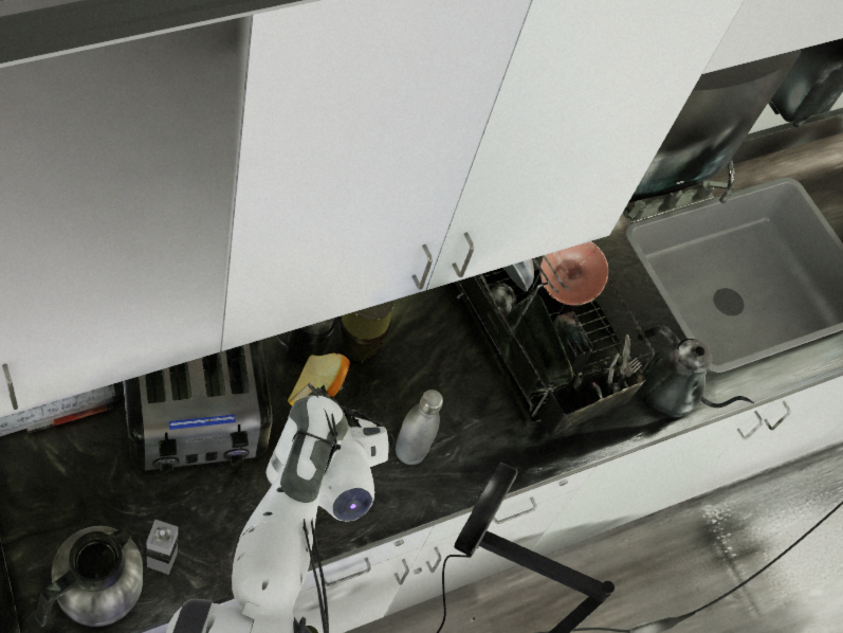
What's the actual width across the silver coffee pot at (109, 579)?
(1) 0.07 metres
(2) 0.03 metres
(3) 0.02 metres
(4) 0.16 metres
4
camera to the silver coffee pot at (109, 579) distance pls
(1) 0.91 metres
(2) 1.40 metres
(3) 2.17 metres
3
